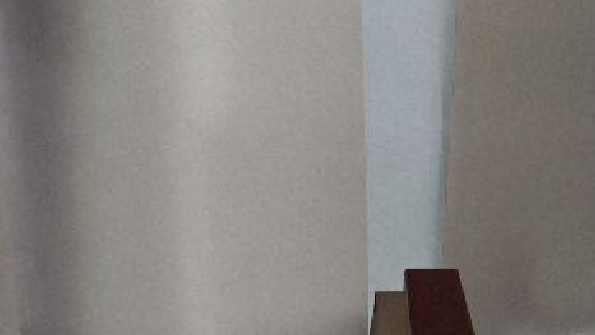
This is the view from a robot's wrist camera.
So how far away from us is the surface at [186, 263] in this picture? 92 mm
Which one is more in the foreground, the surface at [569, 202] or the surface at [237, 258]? the surface at [237, 258]
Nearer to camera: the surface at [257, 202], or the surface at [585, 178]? the surface at [257, 202]
